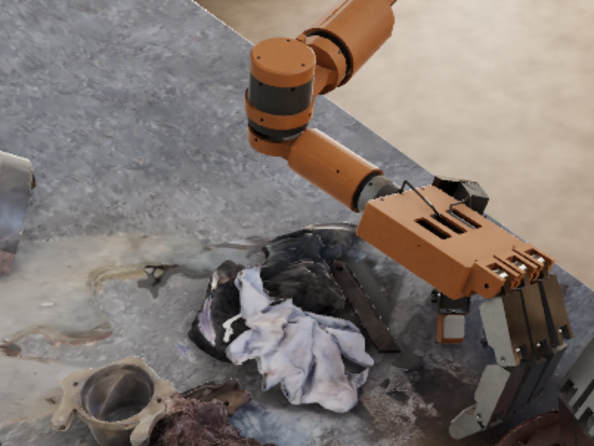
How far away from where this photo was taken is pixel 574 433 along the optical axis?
1.029 meters

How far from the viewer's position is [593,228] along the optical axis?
2540mm

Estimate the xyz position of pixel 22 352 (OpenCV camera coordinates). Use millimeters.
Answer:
(-300, 142, 1289)

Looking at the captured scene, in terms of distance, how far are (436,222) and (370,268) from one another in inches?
9.31

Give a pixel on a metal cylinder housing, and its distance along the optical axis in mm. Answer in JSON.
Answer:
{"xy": [98, 398], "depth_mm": 1193}

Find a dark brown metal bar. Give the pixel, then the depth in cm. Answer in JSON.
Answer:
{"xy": [358, 302], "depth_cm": 130.0}

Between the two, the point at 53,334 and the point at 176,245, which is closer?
the point at 53,334

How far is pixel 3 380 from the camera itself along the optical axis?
126.0 cm

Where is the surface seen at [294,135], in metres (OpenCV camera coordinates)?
(-0.002, -0.091, 1.226)

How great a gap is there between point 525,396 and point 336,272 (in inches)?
12.04

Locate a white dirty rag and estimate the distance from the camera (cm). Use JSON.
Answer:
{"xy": [306, 356], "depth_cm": 119.4}

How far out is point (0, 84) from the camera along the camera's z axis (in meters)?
1.687

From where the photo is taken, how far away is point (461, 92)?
295.1 cm

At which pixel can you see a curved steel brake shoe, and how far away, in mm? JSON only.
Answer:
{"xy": [3, 206], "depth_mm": 1378}

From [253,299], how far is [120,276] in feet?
0.659

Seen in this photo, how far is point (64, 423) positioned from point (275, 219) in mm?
400

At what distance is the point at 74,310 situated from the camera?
4.367 feet

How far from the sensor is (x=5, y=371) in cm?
126.9

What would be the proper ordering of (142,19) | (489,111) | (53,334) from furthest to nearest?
(489,111) > (142,19) > (53,334)

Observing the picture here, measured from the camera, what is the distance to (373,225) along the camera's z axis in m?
1.111

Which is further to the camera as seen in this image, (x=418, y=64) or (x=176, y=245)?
(x=418, y=64)
